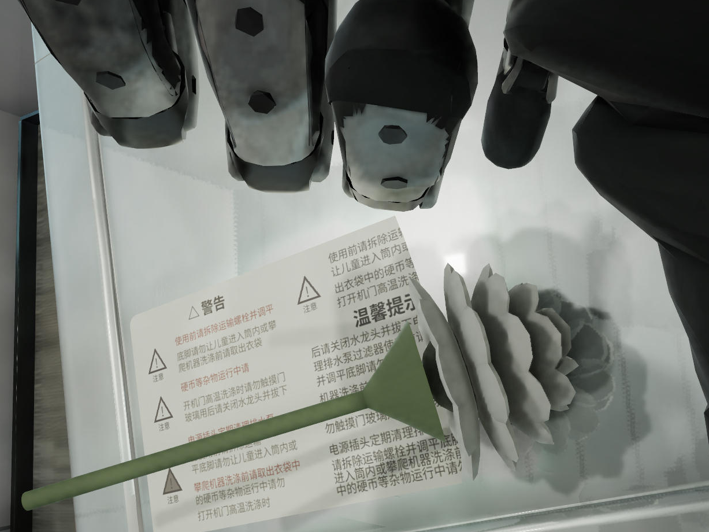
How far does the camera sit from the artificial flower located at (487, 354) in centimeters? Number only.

16.0

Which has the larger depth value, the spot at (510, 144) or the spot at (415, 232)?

spot at (415, 232)

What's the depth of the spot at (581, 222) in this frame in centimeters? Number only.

20.3

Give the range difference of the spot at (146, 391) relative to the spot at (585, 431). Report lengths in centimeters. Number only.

8.5

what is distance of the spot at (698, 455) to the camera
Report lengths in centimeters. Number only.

17.9

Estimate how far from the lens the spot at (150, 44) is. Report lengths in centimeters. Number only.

6.6

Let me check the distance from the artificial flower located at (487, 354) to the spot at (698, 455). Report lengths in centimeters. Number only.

6.8

